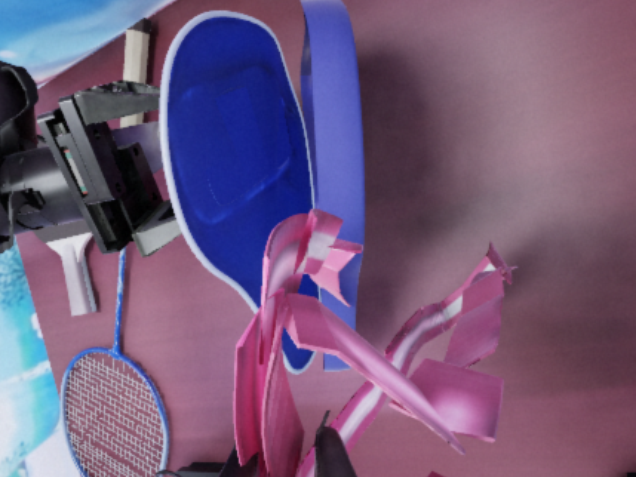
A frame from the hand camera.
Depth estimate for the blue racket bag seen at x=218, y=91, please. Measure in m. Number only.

0.285

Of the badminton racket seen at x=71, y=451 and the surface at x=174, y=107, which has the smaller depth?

surface at x=174, y=107

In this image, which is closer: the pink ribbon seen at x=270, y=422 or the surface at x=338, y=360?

pink ribbon seen at x=270, y=422

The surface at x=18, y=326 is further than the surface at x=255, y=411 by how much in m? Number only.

0.570

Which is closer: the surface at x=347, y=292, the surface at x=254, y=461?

surface at x=254, y=461

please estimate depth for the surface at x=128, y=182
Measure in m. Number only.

0.323

